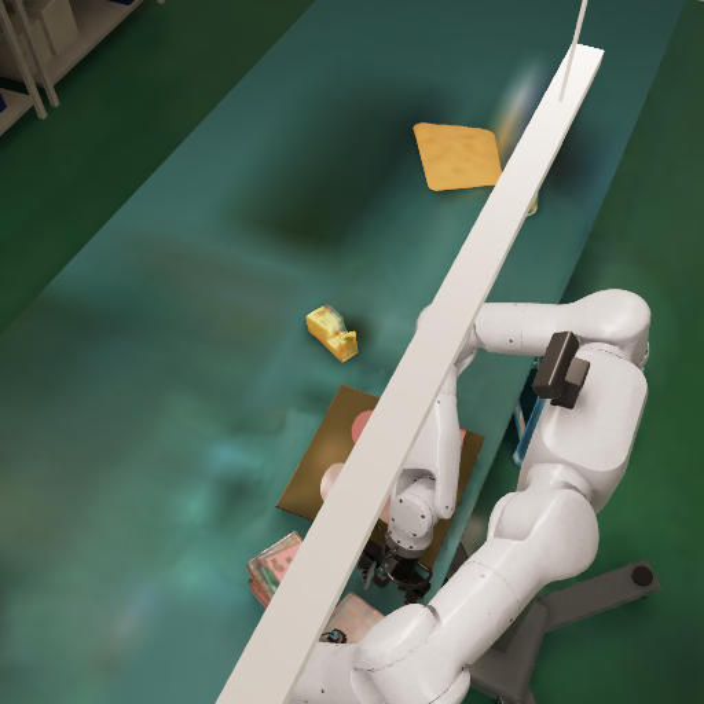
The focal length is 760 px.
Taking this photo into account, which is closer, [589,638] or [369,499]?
[369,499]

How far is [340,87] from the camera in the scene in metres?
2.548

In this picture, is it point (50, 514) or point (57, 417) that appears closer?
point (50, 514)

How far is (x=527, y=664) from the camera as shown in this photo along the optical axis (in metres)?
2.002

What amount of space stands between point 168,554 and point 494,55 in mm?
1997

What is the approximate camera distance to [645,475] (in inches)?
98.64

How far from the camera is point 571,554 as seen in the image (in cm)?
101.8

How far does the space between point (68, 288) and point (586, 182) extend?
150.7 centimetres

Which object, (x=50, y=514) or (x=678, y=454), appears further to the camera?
(x=678, y=454)

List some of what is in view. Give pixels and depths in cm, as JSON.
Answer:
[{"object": "cardboard sheet", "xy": [330, 436], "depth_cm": 167.3}, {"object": "yellow tape dispenser", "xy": [330, 323], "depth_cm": 185.6}, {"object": "orange cloth", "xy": [465, 151], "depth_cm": 230.0}]

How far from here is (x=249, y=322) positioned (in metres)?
1.958

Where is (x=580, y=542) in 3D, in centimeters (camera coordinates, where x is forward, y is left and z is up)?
(103.2, -31.0, -25.7)

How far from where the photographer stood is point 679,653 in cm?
217.2

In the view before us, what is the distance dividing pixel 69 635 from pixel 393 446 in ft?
3.667

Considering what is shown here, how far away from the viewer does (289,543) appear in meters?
1.456

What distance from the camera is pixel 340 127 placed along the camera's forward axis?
2.423 meters

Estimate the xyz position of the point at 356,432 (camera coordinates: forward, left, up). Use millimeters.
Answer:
(1678, -11, -177)

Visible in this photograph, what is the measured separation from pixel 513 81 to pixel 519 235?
2.373 ft
